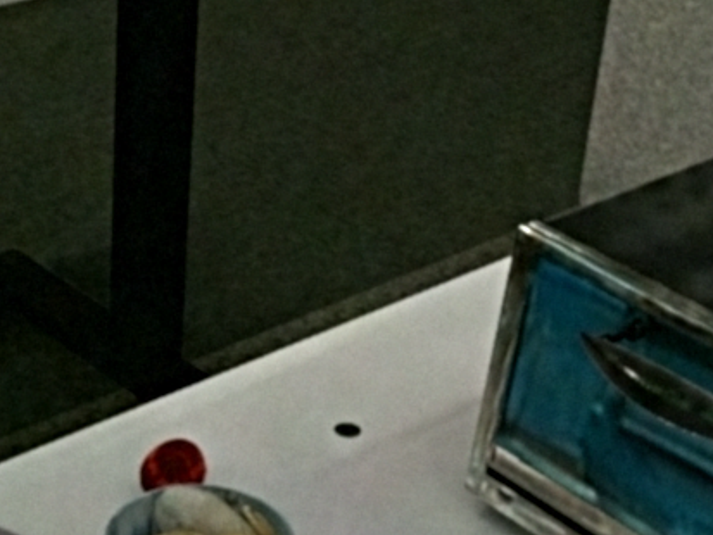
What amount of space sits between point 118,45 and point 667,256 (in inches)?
47.12

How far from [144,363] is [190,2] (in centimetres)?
47.6

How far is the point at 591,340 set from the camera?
108.9cm

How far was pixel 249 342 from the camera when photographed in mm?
2542

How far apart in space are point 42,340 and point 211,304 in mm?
251

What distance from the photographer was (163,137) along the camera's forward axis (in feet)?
7.333

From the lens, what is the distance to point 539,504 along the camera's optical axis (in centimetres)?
120.7

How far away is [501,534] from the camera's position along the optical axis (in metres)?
1.237

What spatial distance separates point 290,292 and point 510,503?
4.802 ft

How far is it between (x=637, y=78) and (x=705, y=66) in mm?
68

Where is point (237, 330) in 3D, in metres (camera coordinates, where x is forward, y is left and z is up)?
(2.568, 0.162, -0.086)

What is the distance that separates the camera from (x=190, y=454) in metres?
1.215

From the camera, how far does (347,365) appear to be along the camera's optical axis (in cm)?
140.6

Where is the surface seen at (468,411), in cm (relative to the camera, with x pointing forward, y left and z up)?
(136.4, -8.1, -10.5)

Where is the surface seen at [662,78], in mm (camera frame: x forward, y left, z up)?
(1529, -247, 153)

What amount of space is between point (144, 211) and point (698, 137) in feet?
3.058

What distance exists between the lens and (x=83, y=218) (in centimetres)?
281.3

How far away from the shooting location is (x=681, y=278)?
1132 mm
